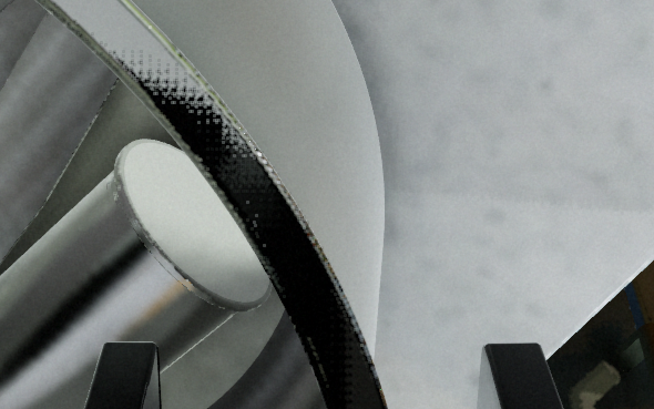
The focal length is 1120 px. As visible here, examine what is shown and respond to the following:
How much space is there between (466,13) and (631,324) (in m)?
0.621

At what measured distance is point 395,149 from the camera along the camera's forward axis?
0.207 meters

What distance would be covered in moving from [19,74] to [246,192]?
0.341ft

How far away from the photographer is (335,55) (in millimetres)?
166

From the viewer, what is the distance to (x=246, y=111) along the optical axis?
0.116 metres

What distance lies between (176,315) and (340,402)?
0.255ft

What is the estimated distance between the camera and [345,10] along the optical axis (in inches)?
7.75

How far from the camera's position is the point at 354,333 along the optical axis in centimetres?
10.2

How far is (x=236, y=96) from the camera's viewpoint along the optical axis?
0.115 m

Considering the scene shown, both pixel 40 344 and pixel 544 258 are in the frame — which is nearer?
pixel 40 344

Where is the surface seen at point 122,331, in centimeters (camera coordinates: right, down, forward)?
(-3.3, 2.1, 18.1)

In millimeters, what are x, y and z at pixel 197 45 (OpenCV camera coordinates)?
(-13, -16, 114)

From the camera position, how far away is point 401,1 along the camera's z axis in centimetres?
19.5

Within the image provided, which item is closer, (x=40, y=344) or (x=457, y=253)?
(x=40, y=344)

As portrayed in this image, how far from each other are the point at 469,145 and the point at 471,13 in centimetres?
2.4

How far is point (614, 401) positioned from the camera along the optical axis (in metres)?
0.650

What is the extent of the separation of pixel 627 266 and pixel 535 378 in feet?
0.268

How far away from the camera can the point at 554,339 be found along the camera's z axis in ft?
0.721

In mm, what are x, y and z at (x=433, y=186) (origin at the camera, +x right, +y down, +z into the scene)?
(20, -3, 209)

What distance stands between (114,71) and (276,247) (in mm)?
21
